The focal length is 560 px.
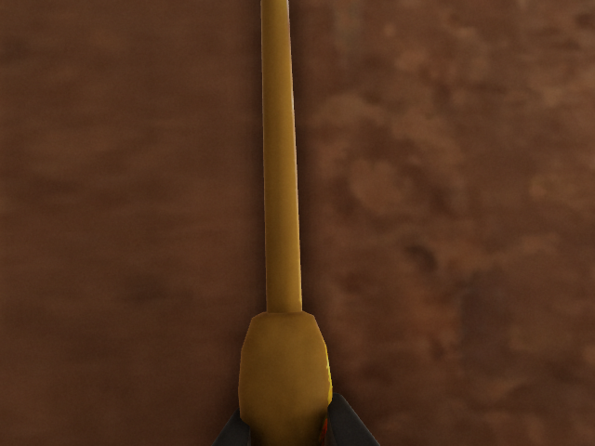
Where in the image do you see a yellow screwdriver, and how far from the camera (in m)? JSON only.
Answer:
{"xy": [295, 343], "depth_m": 0.098}

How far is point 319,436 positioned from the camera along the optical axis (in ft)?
0.323

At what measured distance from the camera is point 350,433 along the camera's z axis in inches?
3.45

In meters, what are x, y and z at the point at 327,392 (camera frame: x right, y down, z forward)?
(0.005, 0.030, 0.100)

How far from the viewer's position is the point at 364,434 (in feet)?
0.286

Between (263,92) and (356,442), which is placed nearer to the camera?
(356,442)

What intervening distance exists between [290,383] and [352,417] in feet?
0.039

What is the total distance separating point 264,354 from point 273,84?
50 millimetres

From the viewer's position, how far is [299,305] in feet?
0.340

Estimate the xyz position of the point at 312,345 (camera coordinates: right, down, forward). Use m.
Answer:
(0.003, 0.022, 0.099)

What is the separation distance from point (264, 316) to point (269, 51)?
5.0cm

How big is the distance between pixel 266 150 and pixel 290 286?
26 millimetres

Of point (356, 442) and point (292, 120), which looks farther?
point (292, 120)

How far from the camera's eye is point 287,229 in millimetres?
104

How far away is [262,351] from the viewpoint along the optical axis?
0.098 m

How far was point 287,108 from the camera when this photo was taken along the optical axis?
0.349 feet

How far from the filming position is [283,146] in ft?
0.345
